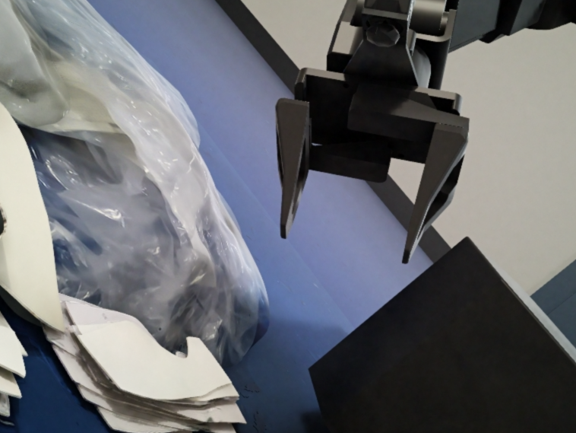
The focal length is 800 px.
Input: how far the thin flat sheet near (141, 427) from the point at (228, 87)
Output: 170.5 cm
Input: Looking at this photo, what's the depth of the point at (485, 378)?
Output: 69.0 cm
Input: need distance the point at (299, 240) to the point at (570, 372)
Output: 84.8 cm
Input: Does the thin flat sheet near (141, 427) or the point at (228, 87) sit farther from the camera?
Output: The point at (228, 87)
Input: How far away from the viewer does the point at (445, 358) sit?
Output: 70.6 cm
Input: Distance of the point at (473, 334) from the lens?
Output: 70.0 cm
